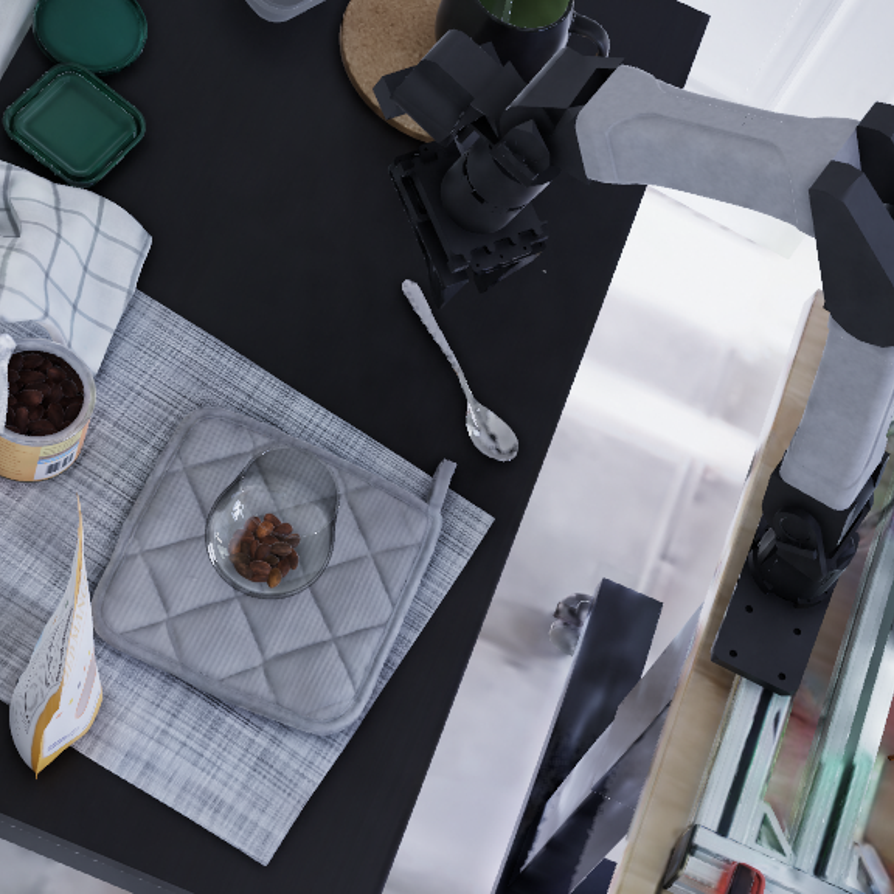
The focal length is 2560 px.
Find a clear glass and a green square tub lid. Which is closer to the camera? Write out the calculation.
Clear glass: pixel (266, 556), depth ≈ 175.7 cm
Green square tub lid: pixel (86, 115), depth ≈ 198.1 cm
Comparison: 175.7 < 198.1
Answer: clear glass
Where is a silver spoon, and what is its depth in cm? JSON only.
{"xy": [483, 438], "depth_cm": 195.1}
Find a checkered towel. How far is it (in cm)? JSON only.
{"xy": [69, 270], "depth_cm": 187.2}
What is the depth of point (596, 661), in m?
2.596
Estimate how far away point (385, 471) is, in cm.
191.4
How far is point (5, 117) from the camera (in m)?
1.954
